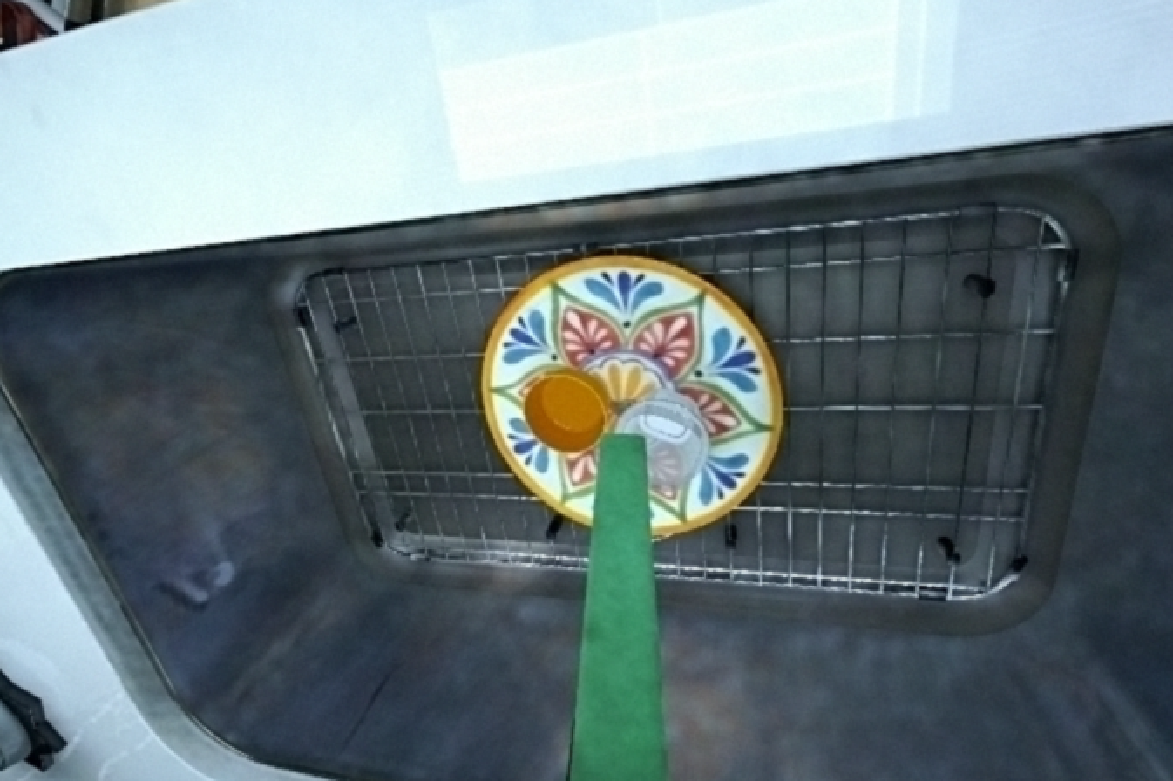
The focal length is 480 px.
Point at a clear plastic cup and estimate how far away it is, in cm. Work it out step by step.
Position in the image: (663, 455)
Endpoints: (643, 399), (693, 477)
Size in pixels = sqrt((693 - 643)^2 + (477 - 399)^2) = 93 px
Physical size ≈ 7.2 cm
Distance from the camera = focal length * physical size / size in pixels = 480 * 7.2 / 93 = 37.2 cm
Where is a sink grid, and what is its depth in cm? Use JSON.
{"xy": [969, 210], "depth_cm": 32.9}
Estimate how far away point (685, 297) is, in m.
0.38
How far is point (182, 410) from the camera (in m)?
0.41
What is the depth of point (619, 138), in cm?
16.1
